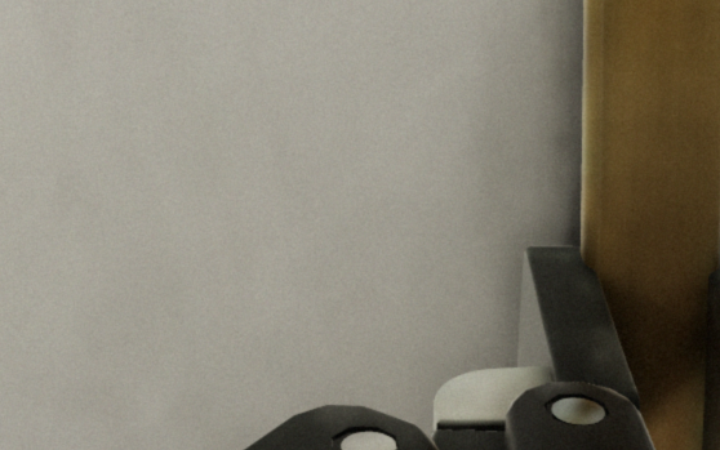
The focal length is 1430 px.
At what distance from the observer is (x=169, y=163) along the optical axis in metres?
0.178

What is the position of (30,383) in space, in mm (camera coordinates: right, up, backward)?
(-42, -20, -184)

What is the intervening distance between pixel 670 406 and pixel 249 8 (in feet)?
0.223

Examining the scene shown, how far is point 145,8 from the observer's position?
174mm

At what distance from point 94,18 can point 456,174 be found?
1.90 inches

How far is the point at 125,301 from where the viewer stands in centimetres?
18.2

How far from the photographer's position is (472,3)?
0.173 m

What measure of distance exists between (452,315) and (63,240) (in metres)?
0.050

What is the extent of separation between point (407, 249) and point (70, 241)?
0.138 feet

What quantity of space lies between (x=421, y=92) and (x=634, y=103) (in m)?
0.031

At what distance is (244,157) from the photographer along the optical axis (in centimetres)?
17.8

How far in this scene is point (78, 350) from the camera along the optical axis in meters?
0.183

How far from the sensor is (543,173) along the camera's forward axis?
0.178 meters

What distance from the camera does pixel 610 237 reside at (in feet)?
0.514

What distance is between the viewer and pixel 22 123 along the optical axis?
177 millimetres

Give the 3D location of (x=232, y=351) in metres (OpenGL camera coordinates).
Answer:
(-0.016, -0.016, -0.183)

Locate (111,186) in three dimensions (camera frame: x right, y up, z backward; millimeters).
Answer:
(-31, 5, -179)
